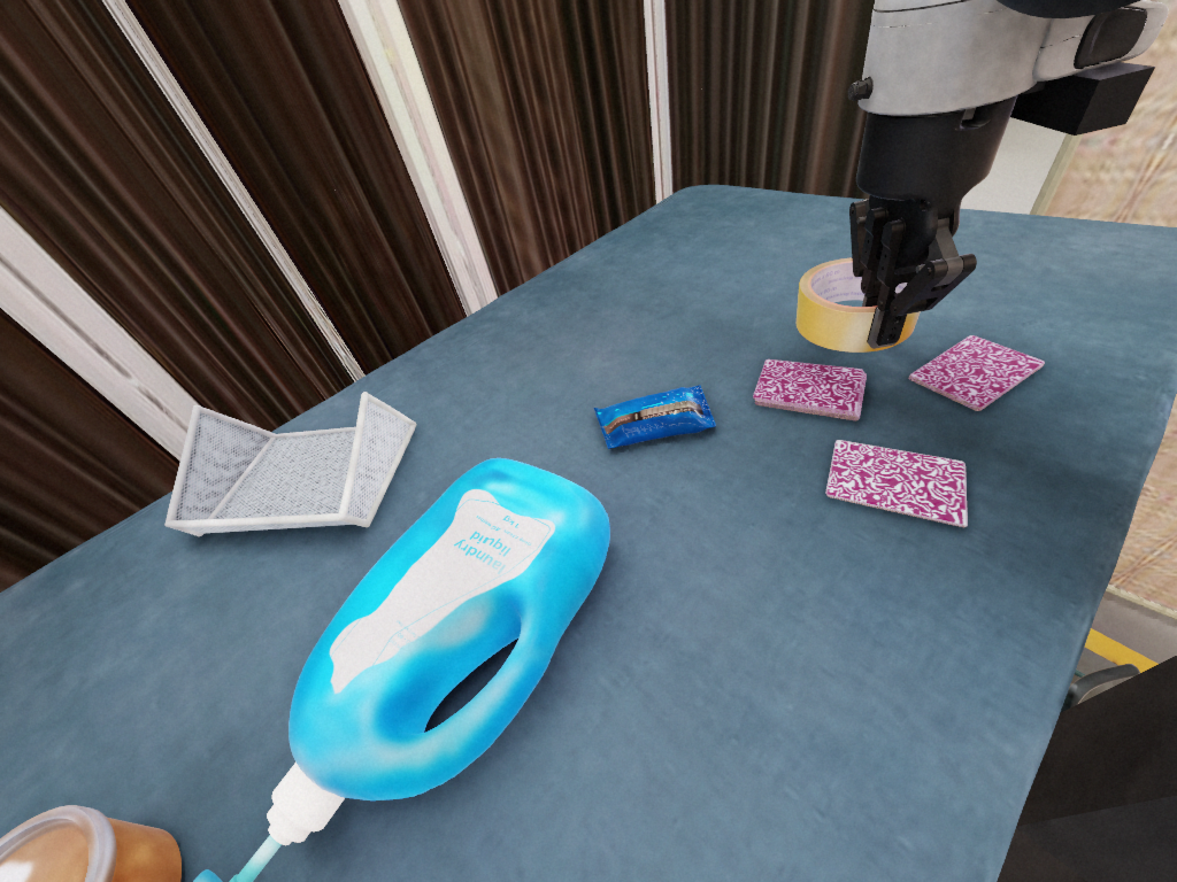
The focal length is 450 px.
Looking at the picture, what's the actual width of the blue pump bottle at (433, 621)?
roughly 13.5 cm
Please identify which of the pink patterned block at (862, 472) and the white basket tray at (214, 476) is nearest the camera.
the pink patterned block
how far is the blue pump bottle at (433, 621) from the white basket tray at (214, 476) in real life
roughly 39.3 cm
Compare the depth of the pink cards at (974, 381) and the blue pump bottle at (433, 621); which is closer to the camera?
the blue pump bottle
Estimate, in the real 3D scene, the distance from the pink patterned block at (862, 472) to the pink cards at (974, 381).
roughly 15.2 cm
